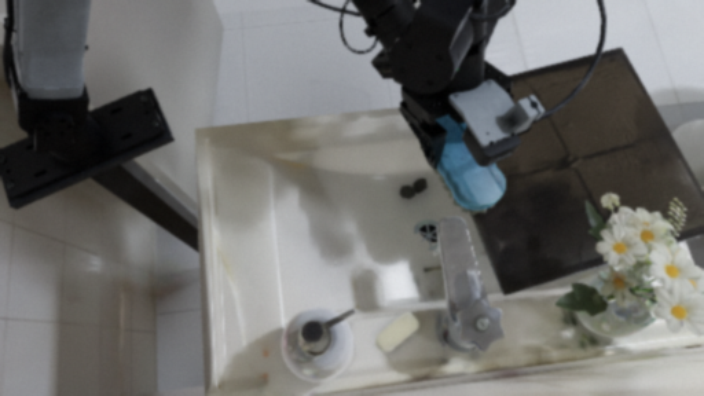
camera distance: the chrome tap knob at (484, 330) less than the spot at pixel (315, 332)? Reply YES or NO.
NO
The daisy bouquet at (646, 244) — depth?
About 454 mm.
How far off is the spot at pixel (484, 120) from the chrome tap knob at (484, 330)?
approx 203 mm
How far off is the white soap dispenser at (325, 343) from the cream soap bar at (384, 337)?
Straight line: 129 mm.
Straight-line distance, the daisy bouquet at (646, 244) to the spot at pixel (76, 24)?
About 542 mm, straight-line.
For this image, is the camera closer to the spot at pixel (613, 143) or not, when compared with the white soap dispenser at (325, 343)? Reply YES or NO.
NO
Say whether the spot at pixel (464, 270) is located less than 380 mm from the camera that shot this. Reply YES or NO.
NO
I'm wondering how far the spot at pixel (613, 143) is from the spot at pixel (464, 270).
Best guess: 282 mm.
